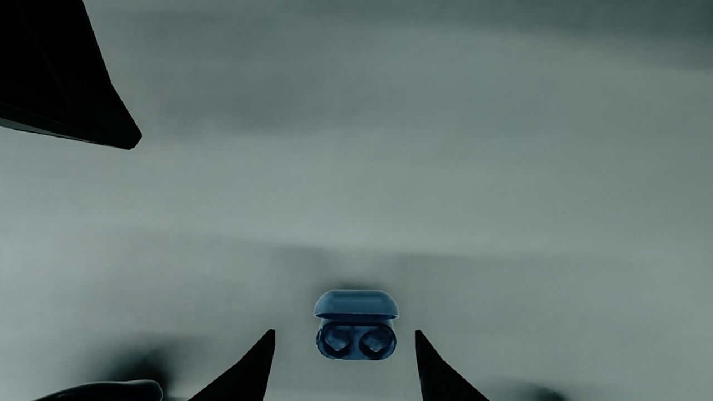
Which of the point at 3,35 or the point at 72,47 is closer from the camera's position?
the point at 3,35

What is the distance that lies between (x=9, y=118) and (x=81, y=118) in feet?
0.10

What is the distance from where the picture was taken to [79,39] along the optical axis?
93 millimetres

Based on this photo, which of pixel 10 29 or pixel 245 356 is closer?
pixel 10 29

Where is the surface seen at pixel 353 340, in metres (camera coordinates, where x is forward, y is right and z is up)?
(0.137, -0.002, -0.079)

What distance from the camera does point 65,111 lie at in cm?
9.1

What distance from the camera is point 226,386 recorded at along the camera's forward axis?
97mm

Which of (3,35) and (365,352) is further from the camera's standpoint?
(365,352)

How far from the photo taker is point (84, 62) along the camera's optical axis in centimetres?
9.8

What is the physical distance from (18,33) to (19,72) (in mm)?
12

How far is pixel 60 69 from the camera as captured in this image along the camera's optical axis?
90mm

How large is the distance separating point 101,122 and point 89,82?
15 mm

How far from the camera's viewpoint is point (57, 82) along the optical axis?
85 mm

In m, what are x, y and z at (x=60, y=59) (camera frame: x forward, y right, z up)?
(0.090, -0.108, 0.052)

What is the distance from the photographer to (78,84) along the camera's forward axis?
96 mm

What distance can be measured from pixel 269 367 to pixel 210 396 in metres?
0.04

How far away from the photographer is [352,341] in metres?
0.14
